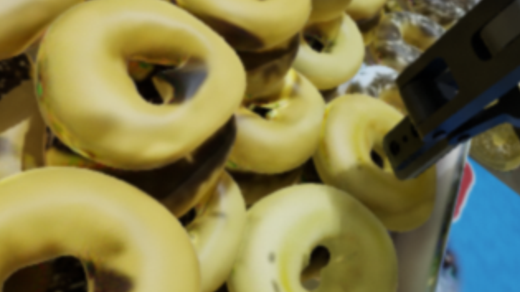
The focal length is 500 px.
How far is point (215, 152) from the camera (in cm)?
20.7
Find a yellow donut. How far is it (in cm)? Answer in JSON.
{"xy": [269, 243], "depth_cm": 22.1}
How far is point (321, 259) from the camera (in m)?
0.255
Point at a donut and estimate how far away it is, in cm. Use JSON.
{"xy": [103, 96], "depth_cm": 16.7}
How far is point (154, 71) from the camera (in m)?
0.214
